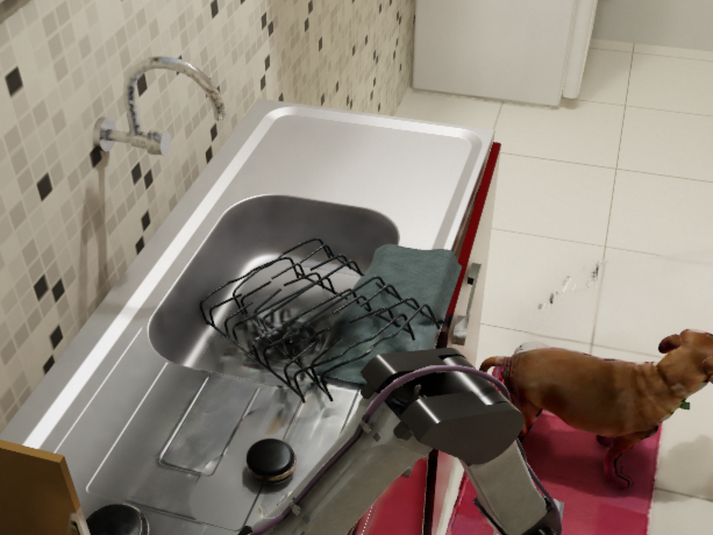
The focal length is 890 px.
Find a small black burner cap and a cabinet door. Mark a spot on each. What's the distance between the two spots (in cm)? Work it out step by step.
Small black burner cap: at (275, 462), depth ~ 120.4 cm
Cabinet door: at (461, 307), depth ~ 160.0 cm
Offset in the image plane ~ 37.4 cm
Depth offset = 160.0 - 120.4 = 39.6 cm
Distance = sqrt(offset in the image plane**2 + depth offset**2) = sqrt(37.4**2 + 39.6**2) = 54.5 cm
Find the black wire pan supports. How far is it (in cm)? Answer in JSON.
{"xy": [289, 384], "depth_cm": 131.0}
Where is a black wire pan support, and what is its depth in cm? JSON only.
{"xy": [432, 318], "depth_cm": 134.0}
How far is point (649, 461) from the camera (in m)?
2.24
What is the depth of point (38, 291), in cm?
135.0
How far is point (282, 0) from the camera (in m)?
2.11
